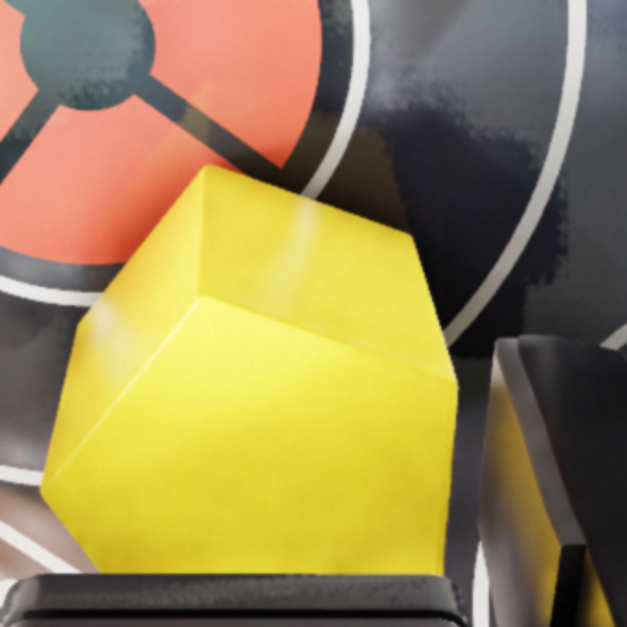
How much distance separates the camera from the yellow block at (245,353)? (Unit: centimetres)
14.6
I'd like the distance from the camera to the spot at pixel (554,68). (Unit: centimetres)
17.8
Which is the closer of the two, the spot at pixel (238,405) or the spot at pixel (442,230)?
spot at pixel (238,405)
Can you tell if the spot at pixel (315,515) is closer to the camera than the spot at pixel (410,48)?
Yes.
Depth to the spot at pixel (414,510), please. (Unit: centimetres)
15.2
